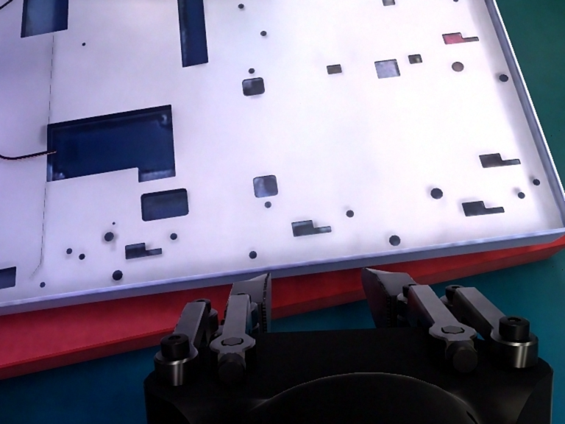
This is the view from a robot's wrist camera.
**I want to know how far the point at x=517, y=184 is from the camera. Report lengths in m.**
0.278 metres

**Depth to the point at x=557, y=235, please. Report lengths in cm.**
26.6 centimetres

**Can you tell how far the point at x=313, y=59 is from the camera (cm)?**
31.4 centimetres

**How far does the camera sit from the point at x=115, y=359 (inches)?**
12.6 inches

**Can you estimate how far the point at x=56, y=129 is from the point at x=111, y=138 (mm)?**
37 millimetres

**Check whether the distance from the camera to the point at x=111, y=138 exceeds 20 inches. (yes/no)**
no

